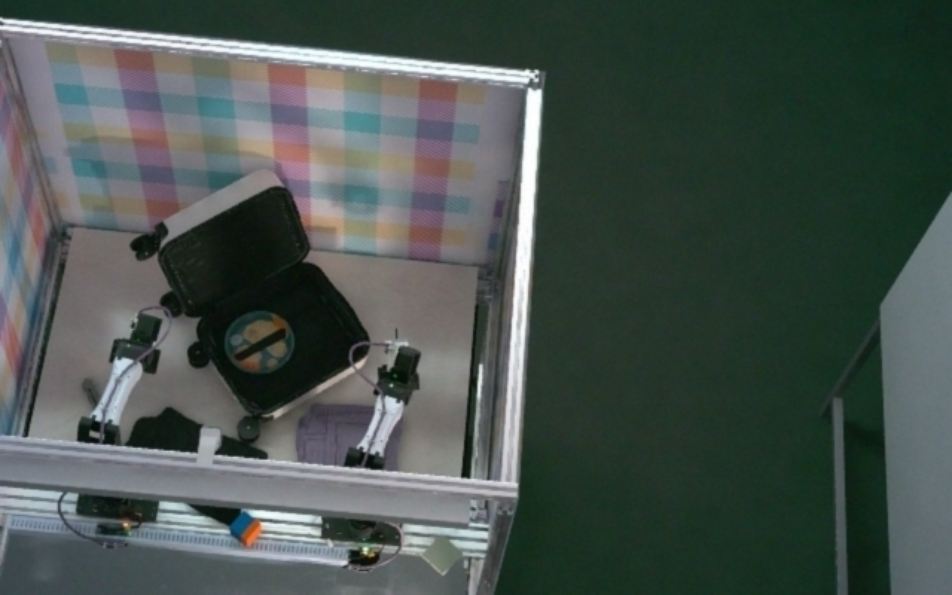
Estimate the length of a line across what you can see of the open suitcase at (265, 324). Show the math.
Actual size ~ 57.0 cm
Edge pixels: (199, 202), (306, 400)
Size in the image = sqrt((306 - 199)**2 + (400 - 202)**2) = 225 px
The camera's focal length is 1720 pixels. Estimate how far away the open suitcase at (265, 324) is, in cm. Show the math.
Depth = focal length * actual size / size in the image = 1720 * 57.0 / 225 = 435.7 cm
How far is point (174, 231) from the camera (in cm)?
424.5
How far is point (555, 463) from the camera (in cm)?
527.5
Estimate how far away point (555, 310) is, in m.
5.512
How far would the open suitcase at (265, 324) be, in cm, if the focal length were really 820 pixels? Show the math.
Depth = focal length * actual size / size in the image = 820 * 57.0 / 225 = 207.7 cm
